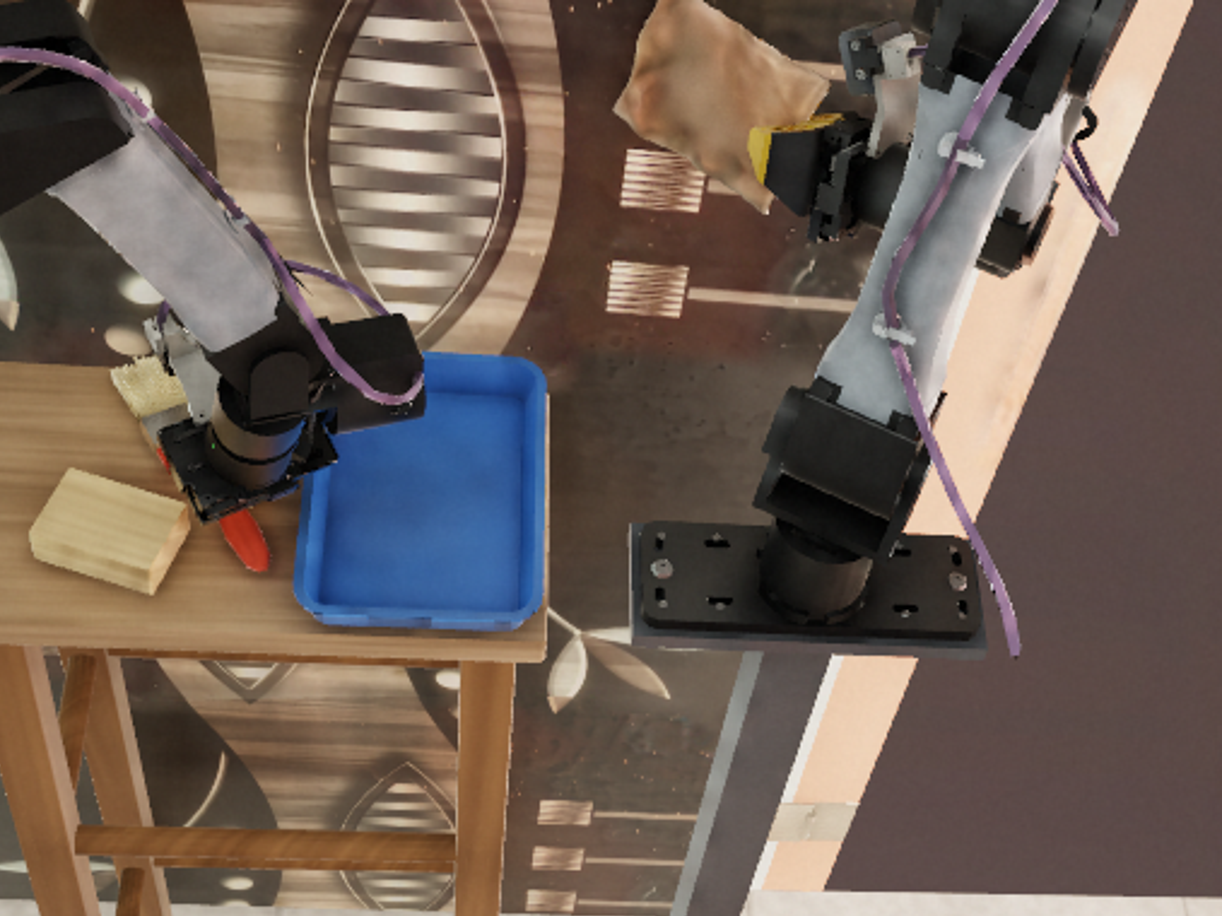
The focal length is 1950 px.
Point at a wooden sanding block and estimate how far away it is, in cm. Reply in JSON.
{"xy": [136, 560], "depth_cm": 131.9}
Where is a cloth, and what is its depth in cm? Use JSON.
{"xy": [731, 85], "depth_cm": 130.5}
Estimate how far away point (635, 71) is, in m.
1.346
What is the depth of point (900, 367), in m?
1.003
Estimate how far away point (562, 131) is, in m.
1.414
